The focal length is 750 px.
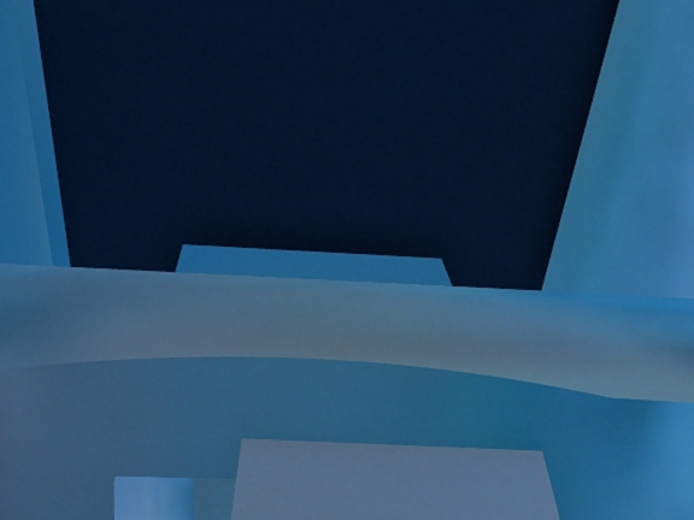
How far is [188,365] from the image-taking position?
0.036 metres

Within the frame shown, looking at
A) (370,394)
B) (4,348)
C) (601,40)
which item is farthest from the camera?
(601,40)

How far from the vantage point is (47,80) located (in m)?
0.068

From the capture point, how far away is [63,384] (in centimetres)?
3.7

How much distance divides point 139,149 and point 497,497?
0.162ft

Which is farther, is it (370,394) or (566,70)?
(566,70)

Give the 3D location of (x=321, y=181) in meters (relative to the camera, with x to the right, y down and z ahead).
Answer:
(-0.003, -0.008, 0.074)

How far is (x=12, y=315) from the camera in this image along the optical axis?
0.019m

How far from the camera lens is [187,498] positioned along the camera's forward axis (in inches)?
2.93

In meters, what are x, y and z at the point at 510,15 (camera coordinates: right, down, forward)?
(0.014, -0.022, 0.065)

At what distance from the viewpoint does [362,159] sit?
0.073 metres

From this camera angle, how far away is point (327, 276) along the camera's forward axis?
0.198 feet

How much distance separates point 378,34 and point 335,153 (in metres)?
0.012

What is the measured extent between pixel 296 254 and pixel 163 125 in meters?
0.019

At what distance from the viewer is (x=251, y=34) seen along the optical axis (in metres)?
0.066

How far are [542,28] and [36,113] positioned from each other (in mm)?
47

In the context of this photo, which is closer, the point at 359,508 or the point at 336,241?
the point at 359,508

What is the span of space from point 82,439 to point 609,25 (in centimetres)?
5.5

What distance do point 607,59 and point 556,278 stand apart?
0.023m

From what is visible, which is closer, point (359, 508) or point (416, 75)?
point (359, 508)

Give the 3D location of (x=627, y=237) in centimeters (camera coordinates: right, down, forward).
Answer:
(2.3, -0.2, 6.0)

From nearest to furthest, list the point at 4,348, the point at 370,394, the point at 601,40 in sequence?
1. the point at 4,348
2. the point at 370,394
3. the point at 601,40

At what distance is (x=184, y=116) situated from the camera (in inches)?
2.76
